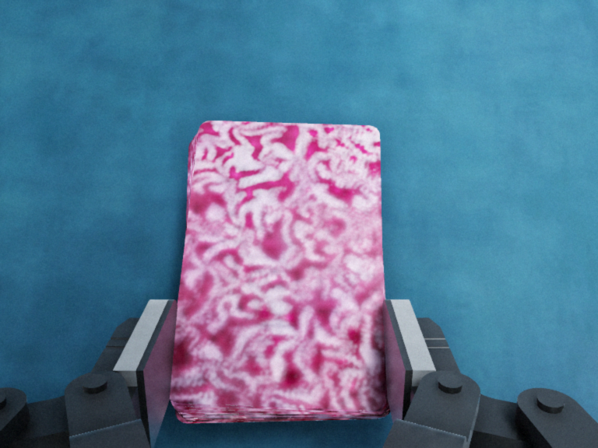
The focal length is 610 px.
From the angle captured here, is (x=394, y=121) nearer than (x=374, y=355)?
No

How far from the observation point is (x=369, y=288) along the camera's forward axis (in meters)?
0.170

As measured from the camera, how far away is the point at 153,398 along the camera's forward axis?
0.141 m

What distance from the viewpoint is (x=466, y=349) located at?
0.198 metres

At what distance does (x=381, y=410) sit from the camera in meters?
0.157

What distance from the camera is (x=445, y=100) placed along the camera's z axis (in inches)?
9.35

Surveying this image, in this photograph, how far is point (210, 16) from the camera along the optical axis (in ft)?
0.836

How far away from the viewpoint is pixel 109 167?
0.225 metres

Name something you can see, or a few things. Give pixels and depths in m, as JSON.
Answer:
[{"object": "pink marbled block", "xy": [275, 343], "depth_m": 0.164}]

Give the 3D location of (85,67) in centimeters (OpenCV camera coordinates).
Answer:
(-8.6, -6.3, 24.4)

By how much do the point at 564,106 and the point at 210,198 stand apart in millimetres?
146

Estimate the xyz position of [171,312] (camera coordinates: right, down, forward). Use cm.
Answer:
(-3.4, 2.3, 16.0)

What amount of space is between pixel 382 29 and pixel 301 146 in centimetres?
9.1

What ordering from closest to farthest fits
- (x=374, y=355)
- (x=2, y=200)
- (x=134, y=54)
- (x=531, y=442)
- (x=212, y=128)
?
(x=531, y=442) → (x=374, y=355) → (x=212, y=128) → (x=2, y=200) → (x=134, y=54)

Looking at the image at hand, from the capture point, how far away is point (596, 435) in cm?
11.0

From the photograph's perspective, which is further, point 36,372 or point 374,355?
point 36,372

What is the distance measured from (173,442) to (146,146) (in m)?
0.107

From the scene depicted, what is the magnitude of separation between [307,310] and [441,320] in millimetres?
57
